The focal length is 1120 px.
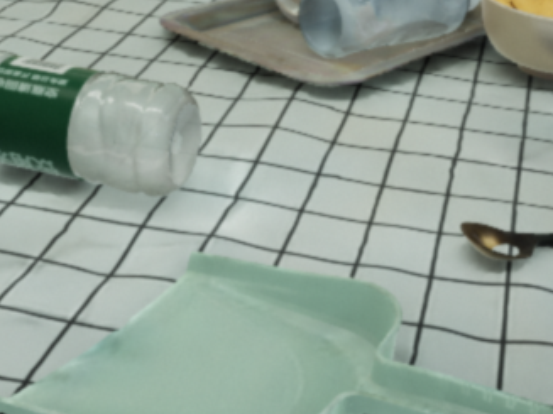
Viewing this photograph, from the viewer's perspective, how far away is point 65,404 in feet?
1.427

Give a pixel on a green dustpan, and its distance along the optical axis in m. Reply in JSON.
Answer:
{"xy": [202, 362], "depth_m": 0.467}

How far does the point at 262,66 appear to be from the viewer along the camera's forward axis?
2.573 feet

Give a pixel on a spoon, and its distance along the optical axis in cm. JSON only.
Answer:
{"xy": [489, 234], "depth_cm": 57.7}

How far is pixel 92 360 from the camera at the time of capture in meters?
0.462

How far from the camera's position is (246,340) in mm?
484

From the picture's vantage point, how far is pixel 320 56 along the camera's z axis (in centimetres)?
80.8

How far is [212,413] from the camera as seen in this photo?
437 mm

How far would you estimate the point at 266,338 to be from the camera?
1.594 feet

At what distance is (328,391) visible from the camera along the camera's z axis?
0.456m
